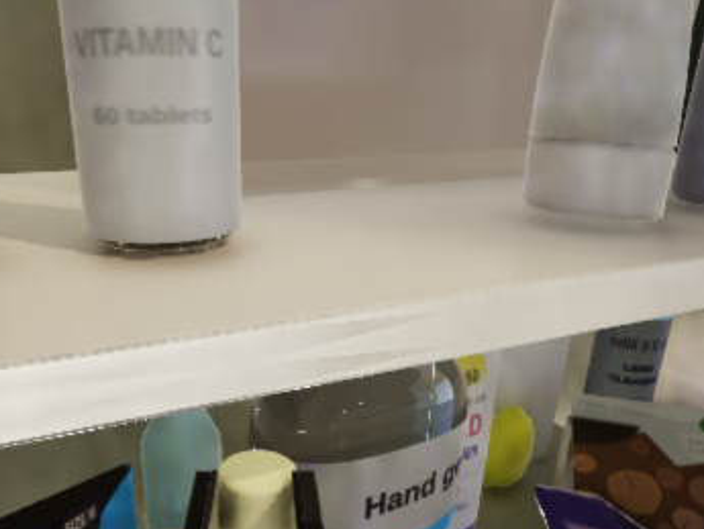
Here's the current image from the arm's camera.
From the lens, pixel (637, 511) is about 39.6 cm away.
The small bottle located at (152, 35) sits 13.7 cm from the camera.
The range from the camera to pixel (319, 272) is 14.6 cm.
